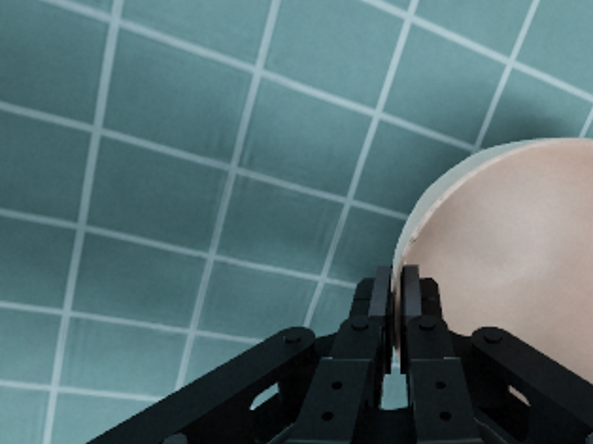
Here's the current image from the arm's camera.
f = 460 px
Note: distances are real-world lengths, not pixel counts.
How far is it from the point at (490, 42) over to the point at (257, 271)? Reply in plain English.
As the crow flies, the point at (490, 42) to the point at (257, 271) is 137 millimetres.
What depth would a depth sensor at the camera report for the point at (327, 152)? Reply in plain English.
The camera sees the point at (327, 152) at a depth of 190 millimetres.
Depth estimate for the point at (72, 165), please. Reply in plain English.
The distance between the lens and the point at (72, 165) is 193 millimetres.
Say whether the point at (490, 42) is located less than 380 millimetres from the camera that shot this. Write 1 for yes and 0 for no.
1
